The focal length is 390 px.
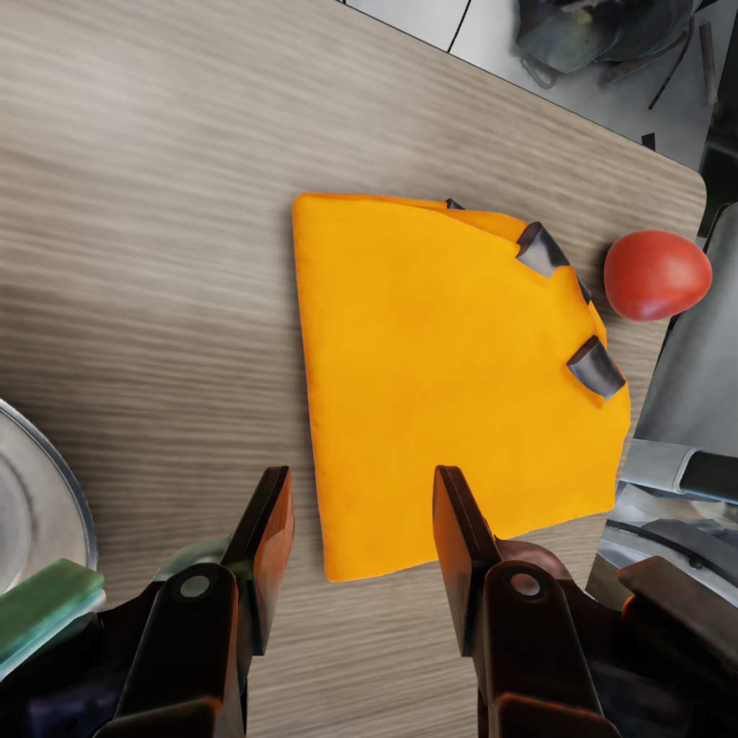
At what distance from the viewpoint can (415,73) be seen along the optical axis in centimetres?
14.2

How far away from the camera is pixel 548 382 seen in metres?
0.175

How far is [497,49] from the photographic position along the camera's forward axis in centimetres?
84.3

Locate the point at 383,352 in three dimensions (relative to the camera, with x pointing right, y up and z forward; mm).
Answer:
(5, 6, 145)

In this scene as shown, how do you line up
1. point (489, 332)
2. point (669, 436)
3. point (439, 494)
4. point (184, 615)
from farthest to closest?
1. point (669, 436)
2. point (489, 332)
3. point (439, 494)
4. point (184, 615)

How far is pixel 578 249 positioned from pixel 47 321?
0.699 ft

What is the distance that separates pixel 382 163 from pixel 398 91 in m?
0.025

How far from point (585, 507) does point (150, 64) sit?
255 millimetres

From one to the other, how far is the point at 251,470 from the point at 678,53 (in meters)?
1.469

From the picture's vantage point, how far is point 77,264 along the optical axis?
12.1cm

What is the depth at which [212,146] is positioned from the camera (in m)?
0.126

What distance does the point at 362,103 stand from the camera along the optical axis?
138 millimetres

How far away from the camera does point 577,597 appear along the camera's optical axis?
0.066 m

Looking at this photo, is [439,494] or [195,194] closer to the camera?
[439,494]

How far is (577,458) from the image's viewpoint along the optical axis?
7.70 inches

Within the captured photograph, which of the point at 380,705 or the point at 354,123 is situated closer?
the point at 354,123

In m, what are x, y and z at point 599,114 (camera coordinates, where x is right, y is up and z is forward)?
(0.569, 0.626, 0.971)
